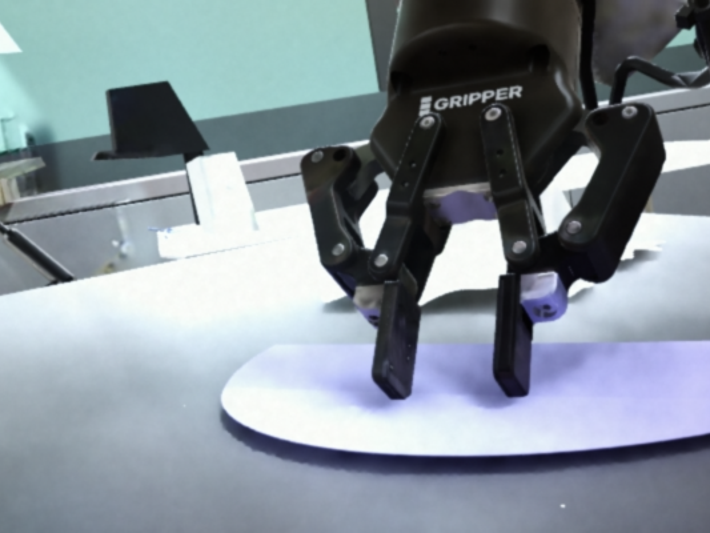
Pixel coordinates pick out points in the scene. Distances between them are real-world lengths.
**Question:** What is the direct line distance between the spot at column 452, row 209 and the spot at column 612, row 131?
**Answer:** 64 mm

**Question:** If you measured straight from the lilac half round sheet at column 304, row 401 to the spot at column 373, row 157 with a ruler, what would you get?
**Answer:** 101 mm

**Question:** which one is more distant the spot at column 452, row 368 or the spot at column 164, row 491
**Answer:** The spot at column 452, row 368

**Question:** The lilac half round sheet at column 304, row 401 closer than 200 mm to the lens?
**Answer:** No

